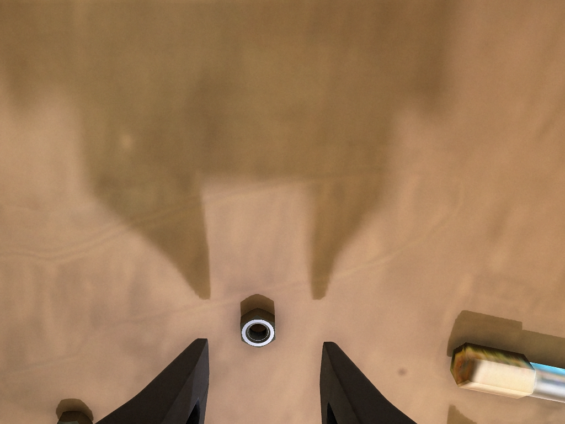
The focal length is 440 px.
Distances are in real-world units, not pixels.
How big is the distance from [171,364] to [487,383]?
0.09 metres

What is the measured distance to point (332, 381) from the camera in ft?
0.31

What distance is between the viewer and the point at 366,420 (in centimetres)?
7.2

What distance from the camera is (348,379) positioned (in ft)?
0.29

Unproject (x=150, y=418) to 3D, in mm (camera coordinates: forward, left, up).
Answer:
(71, 21, -33)

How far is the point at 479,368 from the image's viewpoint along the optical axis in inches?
4.91

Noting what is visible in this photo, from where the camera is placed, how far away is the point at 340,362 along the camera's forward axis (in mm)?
98

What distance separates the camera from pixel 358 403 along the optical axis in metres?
0.08

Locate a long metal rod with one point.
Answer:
(479,372)

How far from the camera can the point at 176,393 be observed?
0.08 meters

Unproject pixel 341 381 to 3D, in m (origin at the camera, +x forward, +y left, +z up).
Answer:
(0.088, -0.012, -0.034)

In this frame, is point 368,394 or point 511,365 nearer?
point 368,394

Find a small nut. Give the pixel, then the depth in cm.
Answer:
(256, 340), 12.7 cm

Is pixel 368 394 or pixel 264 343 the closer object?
pixel 368 394

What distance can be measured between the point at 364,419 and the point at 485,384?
0.07 meters

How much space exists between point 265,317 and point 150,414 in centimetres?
5.6

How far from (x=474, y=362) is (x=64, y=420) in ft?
0.41

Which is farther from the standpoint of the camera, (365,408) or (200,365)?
(200,365)

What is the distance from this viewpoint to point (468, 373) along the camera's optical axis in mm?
125
